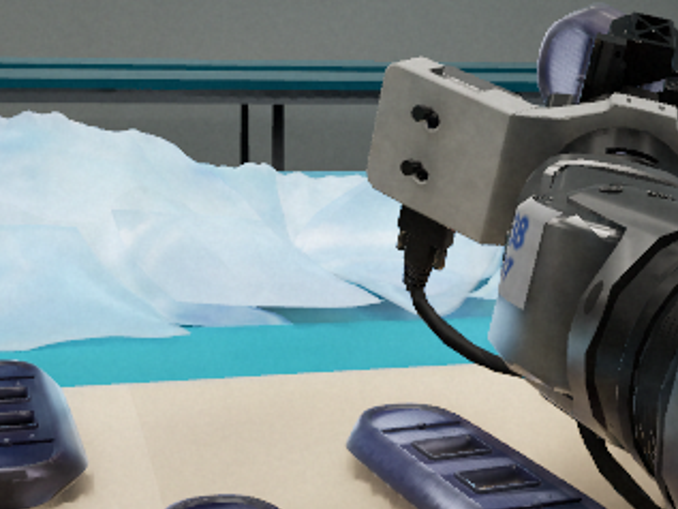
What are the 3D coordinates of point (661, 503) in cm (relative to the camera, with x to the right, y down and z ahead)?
(12.6, 9.7, 50.3)

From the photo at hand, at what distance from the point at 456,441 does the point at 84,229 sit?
0.414 m

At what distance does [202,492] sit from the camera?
0.508 m

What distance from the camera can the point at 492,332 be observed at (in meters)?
0.338

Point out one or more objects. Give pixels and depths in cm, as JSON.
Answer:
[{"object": "plastic bag", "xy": [11, 270], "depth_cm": 80.2}, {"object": "crumpled bag", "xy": [185, 178], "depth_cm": 95.3}]

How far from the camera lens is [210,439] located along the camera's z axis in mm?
571

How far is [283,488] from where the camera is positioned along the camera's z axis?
0.513 metres

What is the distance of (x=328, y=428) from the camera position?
1.928ft

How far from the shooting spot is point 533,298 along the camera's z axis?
31.9cm

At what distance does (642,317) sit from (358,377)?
0.403 m

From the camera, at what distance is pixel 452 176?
0.452 m

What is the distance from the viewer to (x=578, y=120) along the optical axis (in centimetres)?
43.2

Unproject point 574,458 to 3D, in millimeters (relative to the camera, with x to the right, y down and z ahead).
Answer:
(100, 87, 553)

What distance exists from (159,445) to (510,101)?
0.741ft
